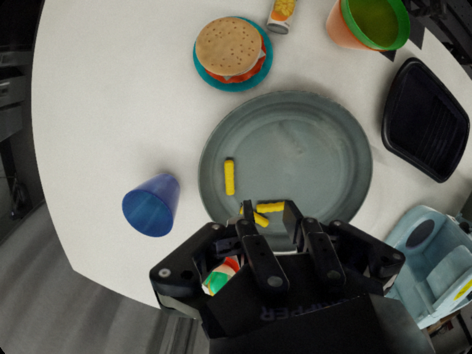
[INFO] move to the toy hamburger at <227, 60> in tool frame: 3 cm to the left, 14 cm up, 4 cm forward
[INFO] pre-approach TCP alignment for the orange cup at <338, 34>: 9 cm to the right, 18 cm up
[INFO] the yellow fry at <230, 187> sideways correction: 3 cm to the left
[INFO] in-plane offset from the gripper axis to the black baking tray at <435, 133>: 34 cm to the right, 9 cm up
[INFO] the small can at <281, 8> from gripper fingertips: 22 cm
[INFO] left or right from the jaws to the blue cup at <139, 209>: left
[INFO] pre-approach TCP alignment for point <433, 172>: 33 cm to the right, 2 cm up
[INFO] horizontal and vertical fingertip correction for point <141, 136>: 17 cm to the left, 6 cm up
